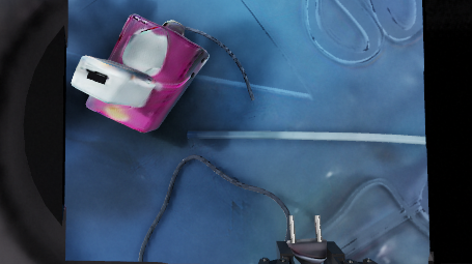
Q: In the wrist camera's image, what's the vertical gap between the whitish-grey rod @ (394, 140) and the gripper's pointing direction?
1) 0.076 metres down 2) 0.076 metres up
A: 2
Q: How much more must the gripper move forward for its fingers to be level with the whitish-grey rod @ (394, 140)?
1) 0.039 metres 2) 0.062 metres
A: 2
Q: relative position of the dark grey cord @ (211, 166) wrt fingertips in gripper coords
1) 0.071 metres right, then 0.051 metres down, then 0.063 metres forward 2) 0.071 metres right, then 0.051 metres up, then 0.063 metres forward 3) 0.071 metres left, then 0.051 metres up, then 0.063 metres forward 4) 0.071 metres left, then 0.051 metres down, then 0.063 metres forward
A: 3
Q: Is the whitish-grey rod @ (394, 140) positioned to the left or right of the gripper in this frame?
1) left 2) right
A: 2
